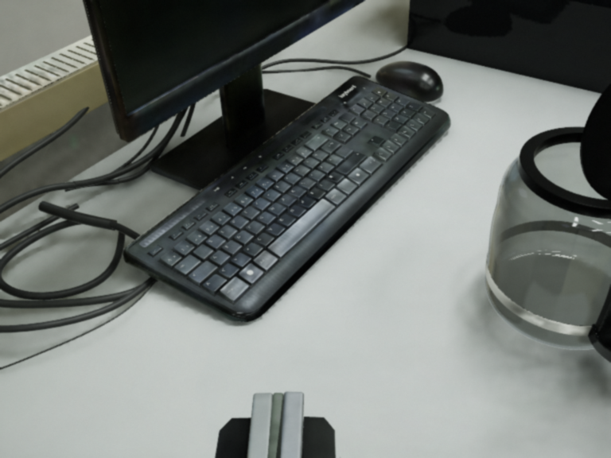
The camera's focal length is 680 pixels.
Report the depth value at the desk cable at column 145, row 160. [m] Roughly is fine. Looks like 0.84 m.
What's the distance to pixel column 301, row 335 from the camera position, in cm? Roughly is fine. Pixel column 301, row 335 sits about 63 cm away.
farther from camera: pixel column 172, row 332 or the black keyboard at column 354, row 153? The black keyboard at column 354, row 153 is further.
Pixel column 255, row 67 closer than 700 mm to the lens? No.
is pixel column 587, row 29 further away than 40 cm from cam Yes.
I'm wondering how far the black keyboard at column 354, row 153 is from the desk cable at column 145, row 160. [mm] approx 260 mm
